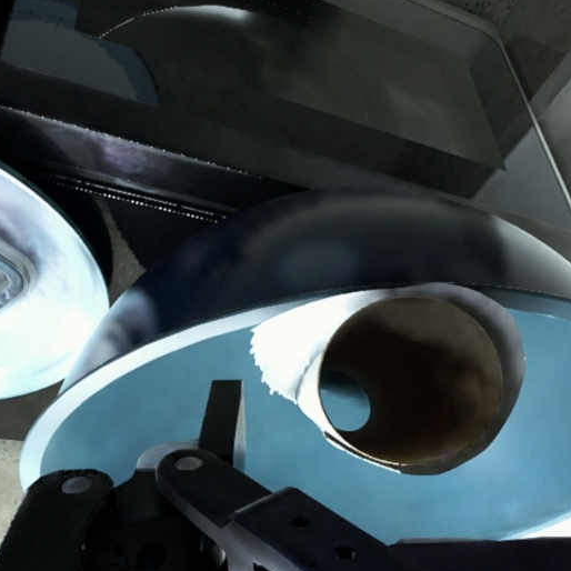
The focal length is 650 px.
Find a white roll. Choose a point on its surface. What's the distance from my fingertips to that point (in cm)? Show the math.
Where the fingertips would meet: at (408, 392), depth ~ 17.3 cm
White roll: at (450, 393), depth ~ 20.7 cm
Ahead = object depth - fingertip depth = 20.7 - 17.3 = 3.4 cm
Right of the fingertips ~ 1.9 cm
Down from the fingertips ~ 0.2 cm
Total distance = sqrt(ahead**2 + right**2 + down**2) = sqrt(3.4**2 + 1.9**2 + 0.2**2) = 3.9 cm
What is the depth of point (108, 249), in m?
0.341
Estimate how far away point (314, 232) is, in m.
0.219
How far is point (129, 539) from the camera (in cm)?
10.8
